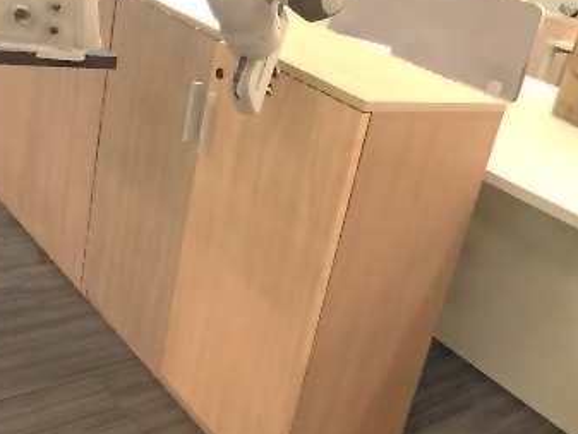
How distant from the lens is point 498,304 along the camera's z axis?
6.811ft

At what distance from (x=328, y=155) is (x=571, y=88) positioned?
1.211 meters

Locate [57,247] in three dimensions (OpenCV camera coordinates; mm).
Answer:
(-670, 88, 2218)

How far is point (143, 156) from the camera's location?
5.835ft

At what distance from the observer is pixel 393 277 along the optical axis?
1458 millimetres

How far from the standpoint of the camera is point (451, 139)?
54.35 inches

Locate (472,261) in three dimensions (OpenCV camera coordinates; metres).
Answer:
(0.547, 0.132, 2.132)

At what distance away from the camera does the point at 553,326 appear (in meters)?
1.943

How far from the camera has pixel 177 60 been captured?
1.622m

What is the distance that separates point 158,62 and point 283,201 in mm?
528

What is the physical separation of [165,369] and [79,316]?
0.393 meters

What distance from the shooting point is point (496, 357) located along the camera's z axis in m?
2.100

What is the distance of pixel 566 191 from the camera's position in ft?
4.880

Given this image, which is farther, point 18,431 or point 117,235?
point 117,235

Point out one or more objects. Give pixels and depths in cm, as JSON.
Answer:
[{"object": "wooden panel", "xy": [266, 206], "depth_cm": 142.0}]

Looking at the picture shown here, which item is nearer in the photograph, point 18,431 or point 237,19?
point 237,19

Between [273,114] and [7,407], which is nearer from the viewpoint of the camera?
[273,114]

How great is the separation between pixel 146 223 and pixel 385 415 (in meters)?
0.723
